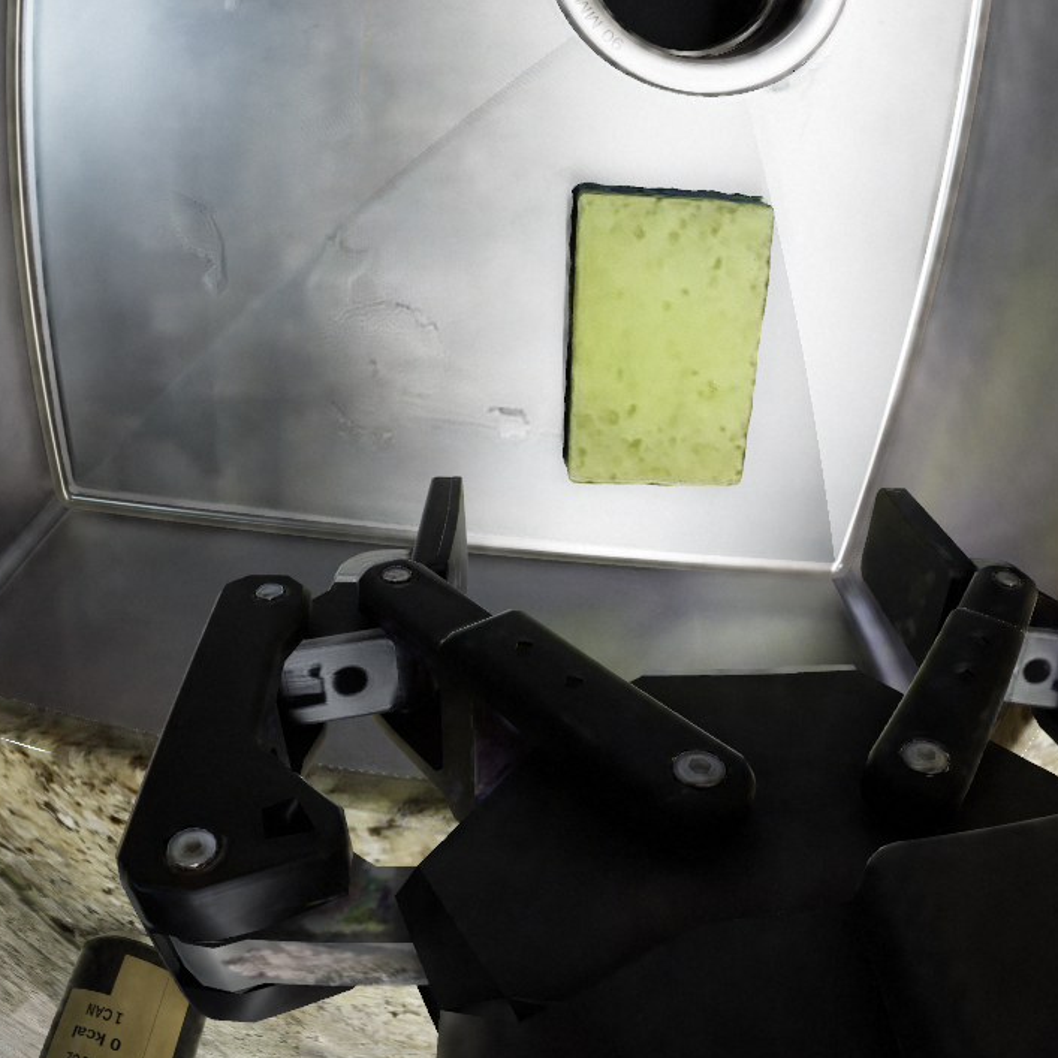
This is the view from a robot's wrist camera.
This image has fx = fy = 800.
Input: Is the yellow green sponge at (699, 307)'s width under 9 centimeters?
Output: Yes.
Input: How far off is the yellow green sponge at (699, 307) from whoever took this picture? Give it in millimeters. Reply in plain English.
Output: In this image, the depth of the yellow green sponge at (699, 307) is roughly 288 millimeters.
